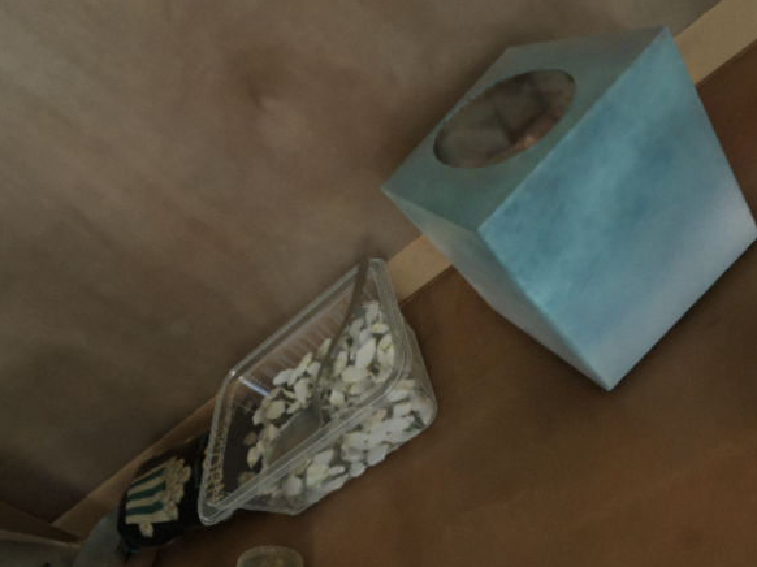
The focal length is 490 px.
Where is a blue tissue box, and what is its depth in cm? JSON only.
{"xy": [510, 185], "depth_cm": 19.8}
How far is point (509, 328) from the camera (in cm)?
32.8
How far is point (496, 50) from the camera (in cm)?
32.9
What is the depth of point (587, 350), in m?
0.24
